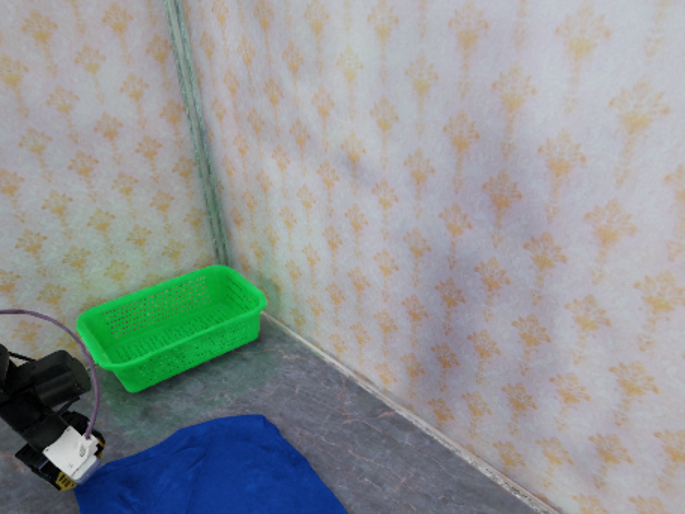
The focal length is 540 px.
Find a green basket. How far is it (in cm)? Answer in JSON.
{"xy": [230, 299], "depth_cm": 133.8}
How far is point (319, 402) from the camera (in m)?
1.063
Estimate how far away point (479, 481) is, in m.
0.886
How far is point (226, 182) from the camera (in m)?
1.259
